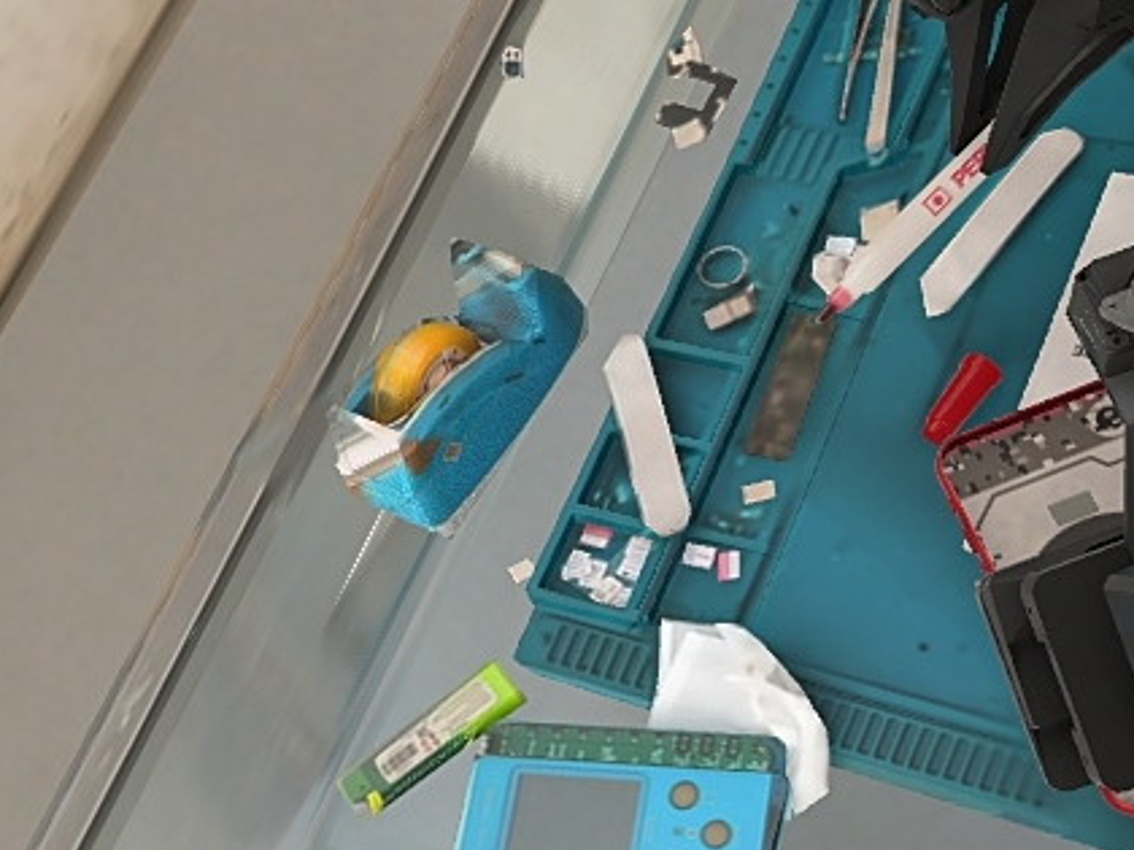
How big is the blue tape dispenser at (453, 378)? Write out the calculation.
Physical size ≈ 11.7 cm
Edges: (370, 504), (530, 264)
Size in pixels = √((530 − 370)² + (504 − 264)²) = 288 px
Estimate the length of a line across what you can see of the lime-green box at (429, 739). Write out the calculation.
Physical size ≈ 8.0 cm
Edges: (348, 801), (512, 678)
Size in pixels = √((512 − 348)² + (801 − 678)²) = 205 px
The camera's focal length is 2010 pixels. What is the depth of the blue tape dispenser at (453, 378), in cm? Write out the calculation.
Depth = focal length × physical size / size in pixels = 2010 × 11.7 / 288 = 81.7 cm
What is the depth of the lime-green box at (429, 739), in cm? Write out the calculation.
Depth = focal length × physical size / size in pixels = 2010 × 8.0 / 205 = 78.4 cm
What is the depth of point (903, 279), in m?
0.81
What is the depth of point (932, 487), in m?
0.77
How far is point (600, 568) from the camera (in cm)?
79.8
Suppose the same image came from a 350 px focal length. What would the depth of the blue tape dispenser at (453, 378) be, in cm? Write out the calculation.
Depth = focal length × physical size / size in pixels = 350 × 11.7 / 288 = 14.2 cm
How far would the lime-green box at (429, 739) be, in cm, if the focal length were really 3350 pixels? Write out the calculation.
Depth = focal length × physical size / size in pixels = 3350 × 8.0 / 205 = 130.7 cm
